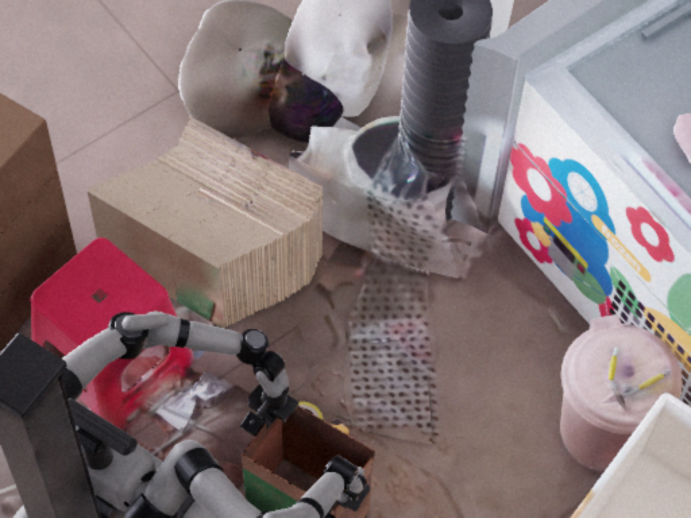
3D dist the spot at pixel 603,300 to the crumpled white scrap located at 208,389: 1.02 m
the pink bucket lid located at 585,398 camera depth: 4.05 m
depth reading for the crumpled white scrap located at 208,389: 4.39 m
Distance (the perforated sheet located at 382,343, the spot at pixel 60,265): 0.86 m
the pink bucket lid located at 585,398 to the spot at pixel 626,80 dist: 0.75 m
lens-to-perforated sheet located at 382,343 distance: 4.48 m
